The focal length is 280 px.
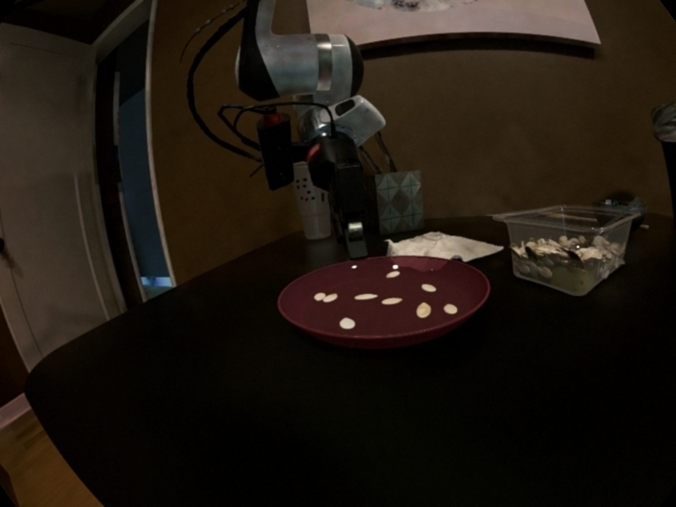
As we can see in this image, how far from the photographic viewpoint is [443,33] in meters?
0.56

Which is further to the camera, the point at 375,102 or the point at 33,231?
the point at 33,231

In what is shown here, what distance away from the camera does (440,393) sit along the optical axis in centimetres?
13.0

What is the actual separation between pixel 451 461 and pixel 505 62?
892mm

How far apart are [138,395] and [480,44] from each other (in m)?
0.97

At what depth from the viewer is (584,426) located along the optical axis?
3.02 inches

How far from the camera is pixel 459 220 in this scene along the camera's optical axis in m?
0.67

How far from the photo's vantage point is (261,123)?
12.27 inches

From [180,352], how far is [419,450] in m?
0.19

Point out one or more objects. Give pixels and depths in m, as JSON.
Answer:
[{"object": "clear plastic box", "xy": [582, 239], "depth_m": 0.174}]

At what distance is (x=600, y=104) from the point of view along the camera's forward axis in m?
0.49

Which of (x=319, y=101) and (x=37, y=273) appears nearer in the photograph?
(x=319, y=101)

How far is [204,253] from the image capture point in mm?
1017

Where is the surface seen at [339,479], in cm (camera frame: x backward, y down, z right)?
(-8.9, 9.1, 0.1)

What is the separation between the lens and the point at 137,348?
0.20 m

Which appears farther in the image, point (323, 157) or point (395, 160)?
point (395, 160)

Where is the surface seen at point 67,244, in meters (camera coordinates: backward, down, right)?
(-0.991, -0.048, -1.412)

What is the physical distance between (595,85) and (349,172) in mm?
884
